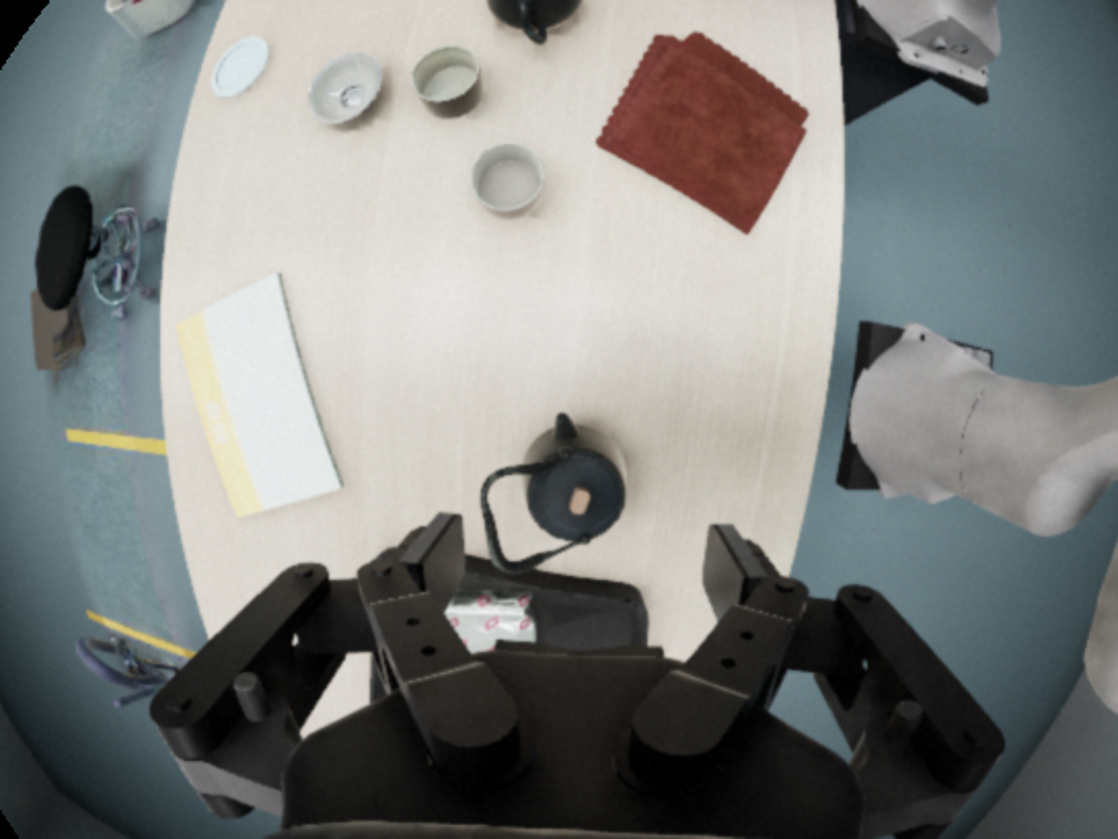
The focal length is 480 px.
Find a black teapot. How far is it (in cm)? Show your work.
Pixel: (576, 498)
Edge pixels: (537, 518), (616, 478)
Size in pixels = √((616 - 537)² + (518 - 478)²) = 89 px
True size ≈ 6.9 cm
Distance = focal length × true size / size in pixels = 480 × 6.9 / 89 = 37.2 cm
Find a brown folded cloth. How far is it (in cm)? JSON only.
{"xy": [666, 42], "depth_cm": 34.1}
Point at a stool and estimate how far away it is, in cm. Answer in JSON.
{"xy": [87, 243], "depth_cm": 58.2}
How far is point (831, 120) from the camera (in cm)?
37.2
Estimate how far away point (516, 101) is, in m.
0.349
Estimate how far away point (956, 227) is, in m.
1.261
